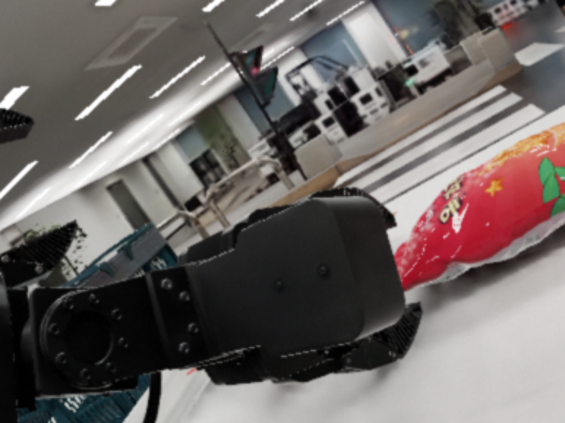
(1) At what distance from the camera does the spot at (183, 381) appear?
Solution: Around 20.6 inches.
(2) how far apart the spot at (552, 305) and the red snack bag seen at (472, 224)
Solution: Around 3.2 inches.
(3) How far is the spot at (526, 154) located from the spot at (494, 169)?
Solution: Around 1.2 inches.
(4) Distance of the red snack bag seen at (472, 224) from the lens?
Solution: Around 14.1 inches.
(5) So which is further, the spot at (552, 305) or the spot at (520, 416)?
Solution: The spot at (552, 305).
